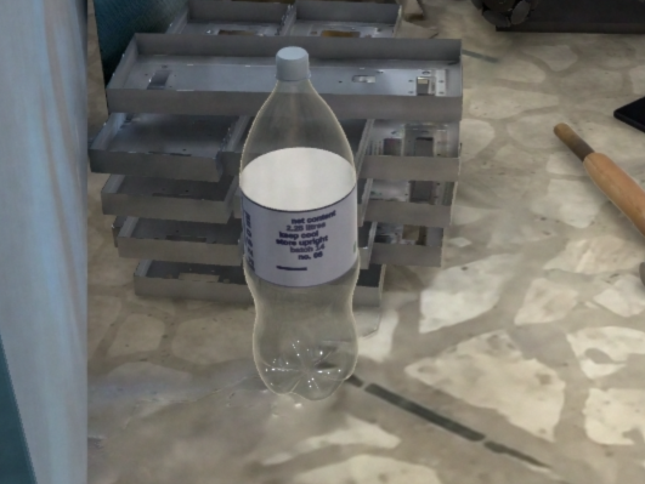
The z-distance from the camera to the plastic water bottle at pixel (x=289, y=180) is 1.0 m.
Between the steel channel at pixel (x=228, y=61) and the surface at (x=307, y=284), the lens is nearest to the surface at (x=307, y=284).
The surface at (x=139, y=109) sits 1.2 m from the camera.
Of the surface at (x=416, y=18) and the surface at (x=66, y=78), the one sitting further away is the surface at (x=416, y=18).
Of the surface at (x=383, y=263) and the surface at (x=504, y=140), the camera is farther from the surface at (x=504, y=140).
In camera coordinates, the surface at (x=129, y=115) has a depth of 1.3 m.
